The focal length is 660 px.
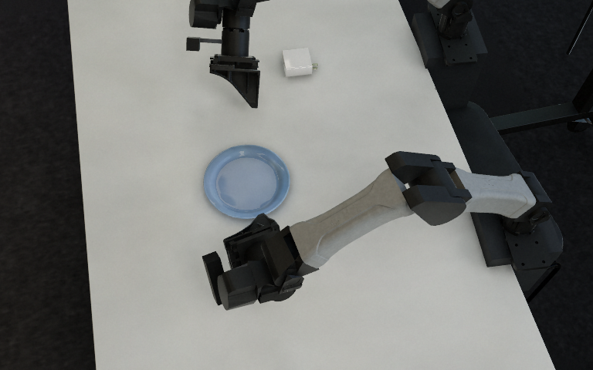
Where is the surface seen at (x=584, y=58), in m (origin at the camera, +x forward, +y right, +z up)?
(2.551, 1.107, 0.485)

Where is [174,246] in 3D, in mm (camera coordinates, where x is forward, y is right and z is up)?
(1285, -237, -119)

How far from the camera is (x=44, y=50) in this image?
2508mm

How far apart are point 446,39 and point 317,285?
0.66 metres

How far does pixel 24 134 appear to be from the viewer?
2.31 meters

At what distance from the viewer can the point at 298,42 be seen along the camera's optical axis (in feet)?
5.12

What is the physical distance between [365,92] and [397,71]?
0.10 meters

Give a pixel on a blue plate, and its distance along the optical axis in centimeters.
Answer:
[226, 183], 135.7 centimeters

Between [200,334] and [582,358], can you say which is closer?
[200,334]

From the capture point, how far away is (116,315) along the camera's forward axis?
3.976 ft

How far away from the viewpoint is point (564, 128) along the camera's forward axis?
2380 mm

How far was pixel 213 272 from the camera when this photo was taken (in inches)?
43.08

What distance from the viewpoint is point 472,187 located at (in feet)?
3.38

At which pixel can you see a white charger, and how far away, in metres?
[301, 65], 1.488 metres

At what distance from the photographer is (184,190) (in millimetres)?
1349

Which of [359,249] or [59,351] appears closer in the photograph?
[359,249]

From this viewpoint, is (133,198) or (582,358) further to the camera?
(582,358)

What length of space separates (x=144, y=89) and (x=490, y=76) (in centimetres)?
148.7

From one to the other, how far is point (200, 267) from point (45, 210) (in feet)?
3.61
